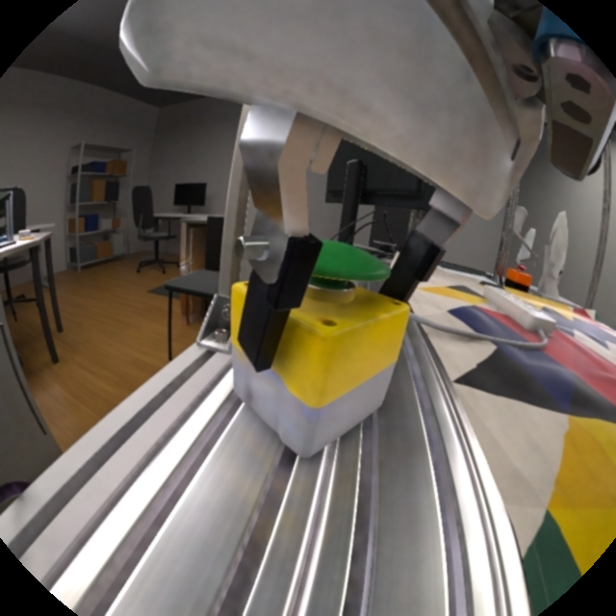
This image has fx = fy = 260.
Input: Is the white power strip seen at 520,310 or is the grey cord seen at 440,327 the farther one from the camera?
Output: the white power strip
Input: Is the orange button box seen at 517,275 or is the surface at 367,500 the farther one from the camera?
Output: the orange button box seen at 517,275
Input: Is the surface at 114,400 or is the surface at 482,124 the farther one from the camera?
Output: the surface at 114,400
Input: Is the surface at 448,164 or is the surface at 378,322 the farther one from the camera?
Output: the surface at 378,322
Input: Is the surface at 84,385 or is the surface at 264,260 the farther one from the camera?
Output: the surface at 84,385
